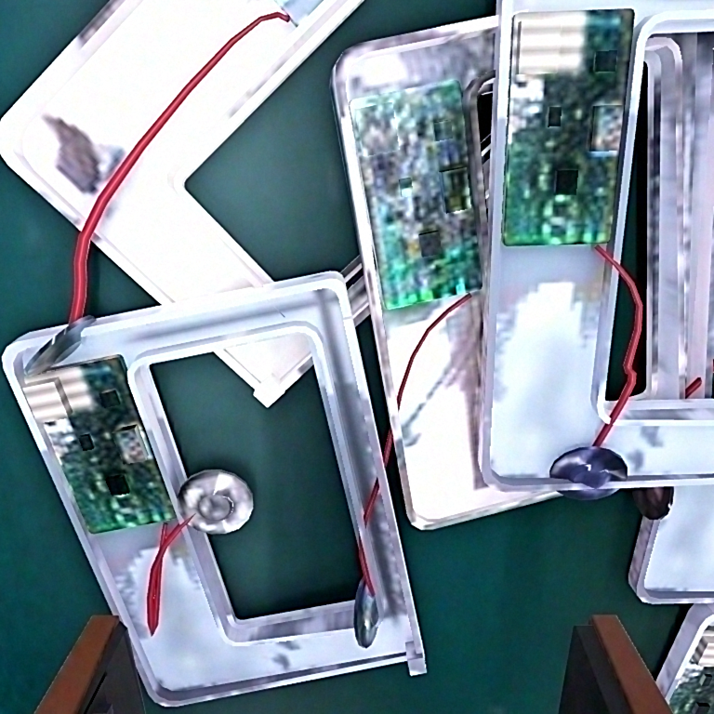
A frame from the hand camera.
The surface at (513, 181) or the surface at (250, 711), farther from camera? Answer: surface at (250, 711)
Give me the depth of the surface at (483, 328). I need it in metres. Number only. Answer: 0.124
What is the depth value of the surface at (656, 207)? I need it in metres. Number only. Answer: 0.123
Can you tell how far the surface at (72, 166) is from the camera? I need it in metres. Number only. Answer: 0.113
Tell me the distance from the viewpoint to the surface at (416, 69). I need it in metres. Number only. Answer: 0.109
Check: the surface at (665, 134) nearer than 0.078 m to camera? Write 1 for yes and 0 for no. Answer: 0
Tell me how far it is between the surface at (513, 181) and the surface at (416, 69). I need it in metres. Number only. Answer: 0.025
